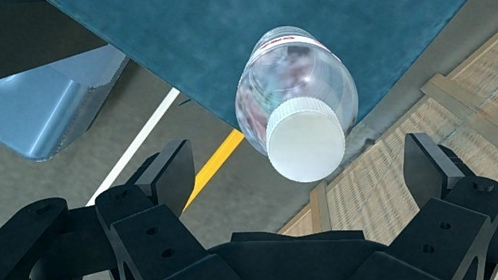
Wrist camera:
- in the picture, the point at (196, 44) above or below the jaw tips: Above.
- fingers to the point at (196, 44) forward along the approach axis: 20 cm.
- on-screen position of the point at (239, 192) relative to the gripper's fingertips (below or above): Below.
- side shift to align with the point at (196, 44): 10 cm left.
